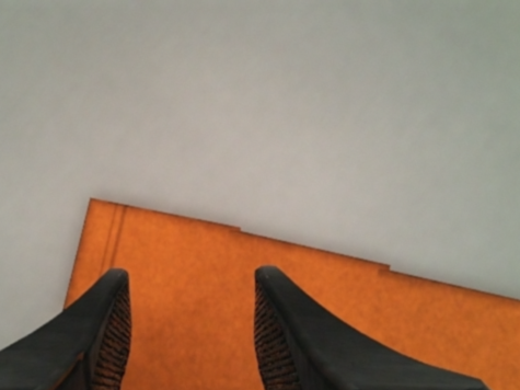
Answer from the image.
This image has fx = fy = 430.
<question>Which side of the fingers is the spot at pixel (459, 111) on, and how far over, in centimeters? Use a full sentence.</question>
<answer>The left/right gap between the gripper fingers and the spot at pixel (459, 111) measures 13.2 cm to the right.</answer>
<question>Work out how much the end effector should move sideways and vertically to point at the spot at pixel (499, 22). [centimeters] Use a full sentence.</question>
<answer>Getting the TCP in line with the spot at pixel (499, 22) takes 15.6 cm to the right and 7.7 cm up.</answer>
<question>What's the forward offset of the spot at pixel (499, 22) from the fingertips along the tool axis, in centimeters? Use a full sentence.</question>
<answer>The forward offset of the spot at pixel (499, 22) from the gripper's fingertips along the gripper's pointing direction is 13.0 cm.</answer>
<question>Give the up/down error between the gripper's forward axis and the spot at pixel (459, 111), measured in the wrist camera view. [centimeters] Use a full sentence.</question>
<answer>For the arm to point straight at the spot at pixel (459, 111), its up/down shift in the gripper's own frame is 3.6 cm up.</answer>
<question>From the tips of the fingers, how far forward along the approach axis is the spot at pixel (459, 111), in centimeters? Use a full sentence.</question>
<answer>The remaining forward travel before the fingers are even with the spot at pixel (459, 111) is 10.8 cm.</answer>
